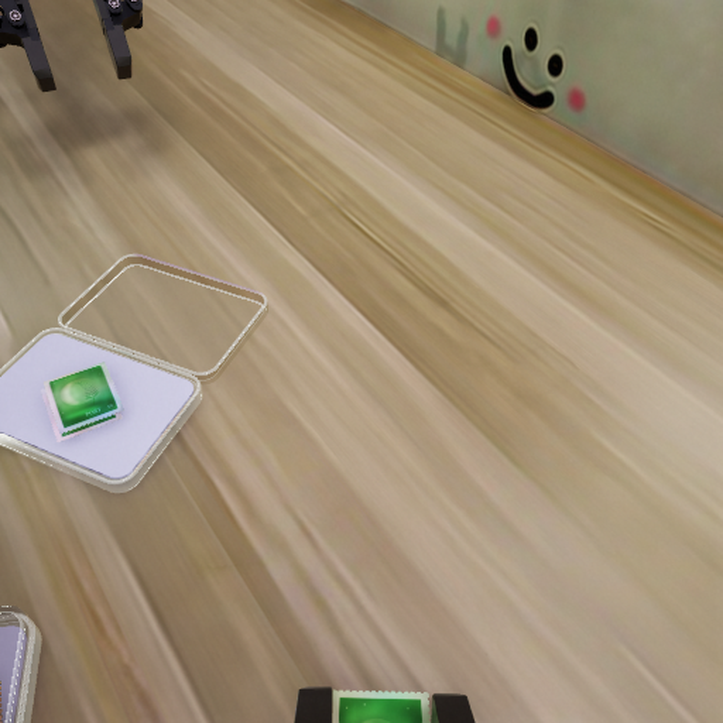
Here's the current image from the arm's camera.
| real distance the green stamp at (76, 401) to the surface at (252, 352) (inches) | 3.0 |
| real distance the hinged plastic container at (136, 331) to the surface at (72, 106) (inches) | 9.2 |
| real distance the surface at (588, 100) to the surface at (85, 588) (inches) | 15.6 |
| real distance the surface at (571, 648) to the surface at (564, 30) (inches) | 14.5 |
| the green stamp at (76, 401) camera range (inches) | 10.4 |
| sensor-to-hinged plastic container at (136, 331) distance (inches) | 12.0 |
